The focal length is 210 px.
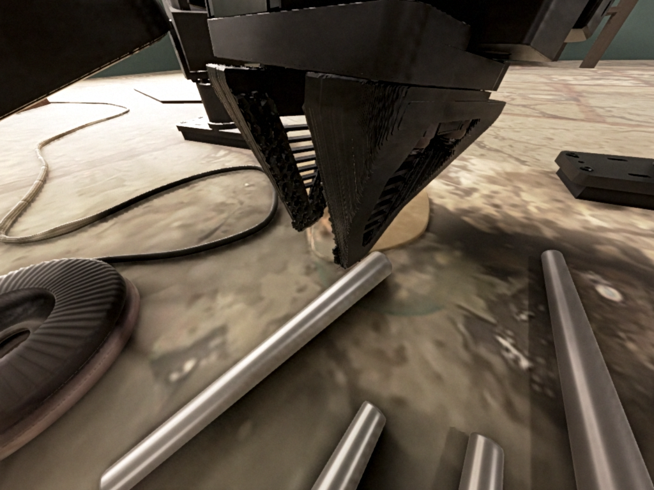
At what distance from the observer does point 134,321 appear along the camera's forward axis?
122 millimetres

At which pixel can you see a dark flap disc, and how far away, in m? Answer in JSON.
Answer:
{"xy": [43, 297], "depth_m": 0.124}

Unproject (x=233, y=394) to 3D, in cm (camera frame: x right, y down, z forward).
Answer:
(-4.0, 6.4, 8.9)

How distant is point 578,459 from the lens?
7.4 centimetres

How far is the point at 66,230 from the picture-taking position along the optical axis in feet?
0.614

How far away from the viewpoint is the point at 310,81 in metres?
0.040

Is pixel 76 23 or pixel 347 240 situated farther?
pixel 347 240

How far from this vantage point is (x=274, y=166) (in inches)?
3.56

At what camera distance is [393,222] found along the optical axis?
18.3 cm

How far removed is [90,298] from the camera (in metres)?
0.114

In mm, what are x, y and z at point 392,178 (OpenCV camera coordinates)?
(26, -26, 82)

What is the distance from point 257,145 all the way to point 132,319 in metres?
0.125

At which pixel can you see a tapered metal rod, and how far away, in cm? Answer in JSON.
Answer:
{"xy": [274, 355], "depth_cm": 9.8}

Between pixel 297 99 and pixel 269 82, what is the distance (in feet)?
0.042

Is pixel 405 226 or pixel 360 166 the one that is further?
pixel 405 226

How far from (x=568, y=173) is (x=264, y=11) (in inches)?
12.23

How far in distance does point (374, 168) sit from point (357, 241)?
0.045 meters

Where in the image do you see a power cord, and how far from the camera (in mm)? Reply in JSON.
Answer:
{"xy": [75, 225], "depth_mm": 190}

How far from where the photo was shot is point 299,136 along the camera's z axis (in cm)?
9.7

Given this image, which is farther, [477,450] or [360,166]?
[477,450]
